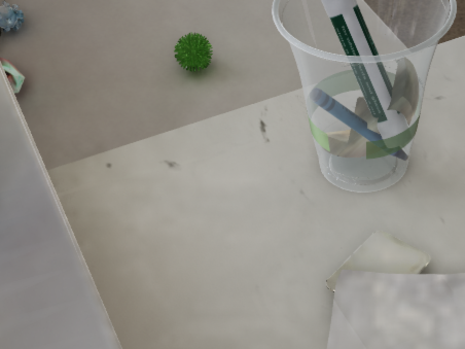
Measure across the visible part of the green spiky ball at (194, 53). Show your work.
Real size ≈ 3.7 cm
Endpoints: (185, 35), (202, 68)
Size in the image = sqrt((202 - 185)^2 + (68 - 35)^2) = 37 px
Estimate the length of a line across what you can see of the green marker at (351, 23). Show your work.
Real size ≈ 1.7 cm
Endpoints: (335, 31), (363, 18)
Size in the image = sqrt((363 - 335)^2 + (31 - 18)^2) = 31 px
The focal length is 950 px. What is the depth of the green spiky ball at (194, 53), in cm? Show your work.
Depth = focal length * real size / size in the image = 950 * 3.7 / 37 = 95.0 cm
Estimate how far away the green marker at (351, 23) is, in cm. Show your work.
Depth = focal length * real size / size in the image = 950 * 1.7 / 31 = 52.1 cm
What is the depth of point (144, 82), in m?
0.984
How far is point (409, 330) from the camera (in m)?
0.484
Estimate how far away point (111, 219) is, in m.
0.550
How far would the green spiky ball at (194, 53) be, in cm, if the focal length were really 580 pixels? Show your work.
Depth = focal length * real size / size in the image = 580 * 3.7 / 37 = 58.0 cm
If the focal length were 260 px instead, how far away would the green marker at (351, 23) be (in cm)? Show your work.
Depth = focal length * real size / size in the image = 260 * 1.7 / 31 = 14.3 cm
